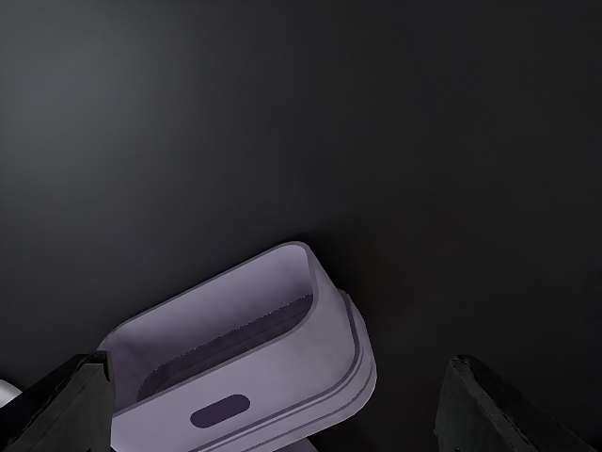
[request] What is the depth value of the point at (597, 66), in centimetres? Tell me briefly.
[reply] The z-distance from the camera to the point at (597, 66) is 16.3 centimeters.
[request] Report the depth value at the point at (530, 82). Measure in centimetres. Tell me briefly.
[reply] In this image, the depth of the point at (530, 82) is roughly 16.3 centimeters.
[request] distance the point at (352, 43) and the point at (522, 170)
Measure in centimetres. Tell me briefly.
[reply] The Euclidean distance from the point at (352, 43) to the point at (522, 170) measures 6.1 centimeters.
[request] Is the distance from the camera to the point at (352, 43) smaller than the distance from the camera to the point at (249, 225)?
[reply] yes
